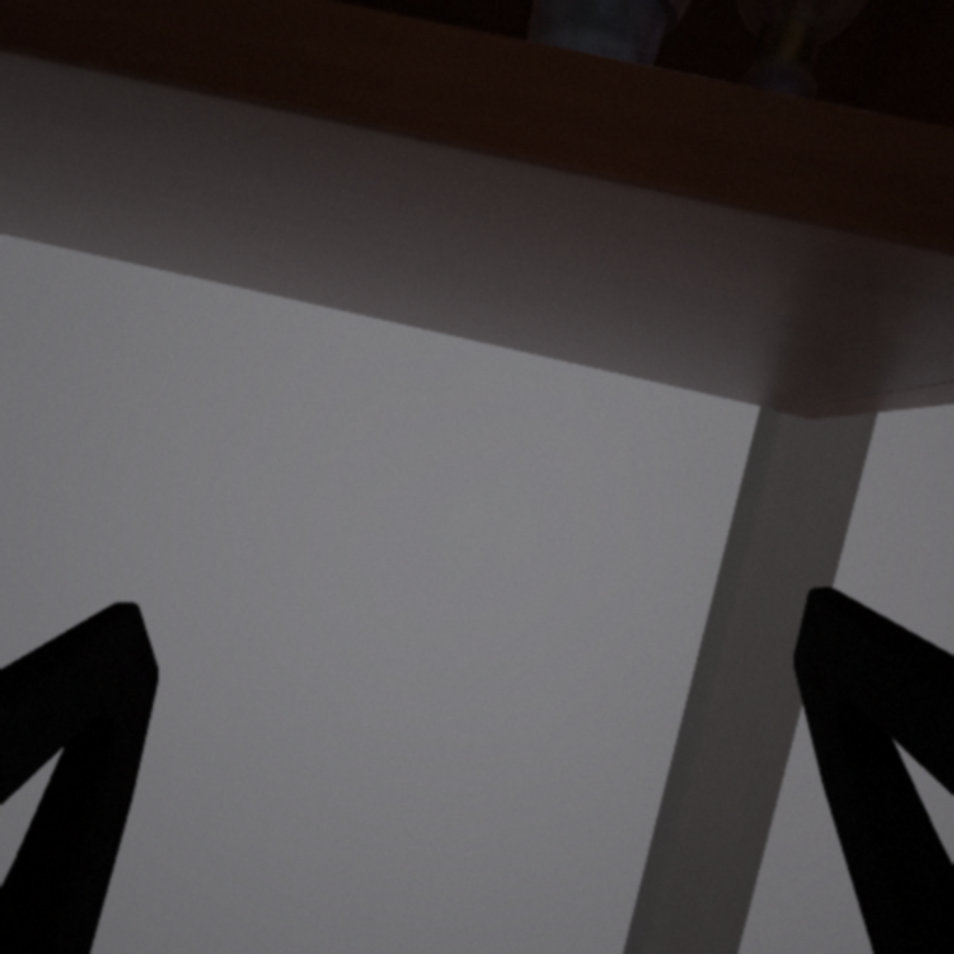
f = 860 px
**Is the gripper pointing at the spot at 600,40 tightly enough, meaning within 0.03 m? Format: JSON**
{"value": false}

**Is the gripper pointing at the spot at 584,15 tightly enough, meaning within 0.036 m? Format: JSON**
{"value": false}

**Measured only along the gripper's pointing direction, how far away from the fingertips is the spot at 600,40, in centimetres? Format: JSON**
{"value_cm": 17.3}

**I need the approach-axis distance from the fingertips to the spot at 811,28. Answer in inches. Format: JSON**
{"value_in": 9.9}

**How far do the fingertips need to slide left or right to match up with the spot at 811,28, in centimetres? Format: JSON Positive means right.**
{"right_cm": 11.9}

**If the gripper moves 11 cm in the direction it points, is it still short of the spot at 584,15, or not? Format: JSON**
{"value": true}

